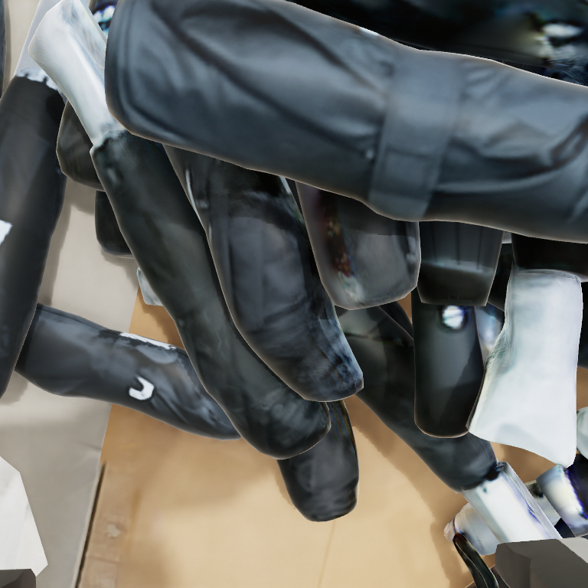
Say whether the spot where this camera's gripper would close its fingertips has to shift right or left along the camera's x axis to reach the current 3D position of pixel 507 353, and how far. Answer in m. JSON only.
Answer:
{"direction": "right", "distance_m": 0.102}

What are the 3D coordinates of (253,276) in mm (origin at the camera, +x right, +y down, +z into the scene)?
(-20, -9, 231)

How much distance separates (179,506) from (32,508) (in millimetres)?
117

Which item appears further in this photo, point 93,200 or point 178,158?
point 93,200

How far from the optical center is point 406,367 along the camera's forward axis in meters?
0.293

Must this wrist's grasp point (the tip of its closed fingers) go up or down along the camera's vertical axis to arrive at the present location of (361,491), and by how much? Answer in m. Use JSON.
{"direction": "down", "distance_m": 0.112}

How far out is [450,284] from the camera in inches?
8.61

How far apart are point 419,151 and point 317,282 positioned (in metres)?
0.103

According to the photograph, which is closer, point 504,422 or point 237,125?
point 237,125

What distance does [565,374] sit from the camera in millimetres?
208

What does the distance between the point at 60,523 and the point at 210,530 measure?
0.119 metres

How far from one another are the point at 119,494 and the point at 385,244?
0.313 metres

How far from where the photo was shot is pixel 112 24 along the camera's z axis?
0.148m

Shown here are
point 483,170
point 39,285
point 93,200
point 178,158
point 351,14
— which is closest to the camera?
point 483,170

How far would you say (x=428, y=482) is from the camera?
1.298 ft

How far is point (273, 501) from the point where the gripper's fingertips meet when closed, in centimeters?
32.7

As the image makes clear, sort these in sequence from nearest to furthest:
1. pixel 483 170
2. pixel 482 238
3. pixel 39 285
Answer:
pixel 483 170 → pixel 482 238 → pixel 39 285

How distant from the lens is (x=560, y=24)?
0.163 meters

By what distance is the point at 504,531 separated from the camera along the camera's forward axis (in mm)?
304

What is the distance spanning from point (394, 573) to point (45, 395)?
321 millimetres

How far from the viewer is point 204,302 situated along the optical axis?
269 mm

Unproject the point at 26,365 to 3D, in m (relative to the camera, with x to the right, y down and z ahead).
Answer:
(-0.193, 0.052, 0.342)

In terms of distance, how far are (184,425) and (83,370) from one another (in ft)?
0.268

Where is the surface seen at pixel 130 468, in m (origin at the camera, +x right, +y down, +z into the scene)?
(-0.131, 0.140, 0.379)

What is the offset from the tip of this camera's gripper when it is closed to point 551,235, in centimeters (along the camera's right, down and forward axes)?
(9.5, -7.3, 8.7)

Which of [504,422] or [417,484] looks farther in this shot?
[417,484]

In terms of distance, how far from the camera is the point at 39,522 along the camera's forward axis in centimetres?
37.9
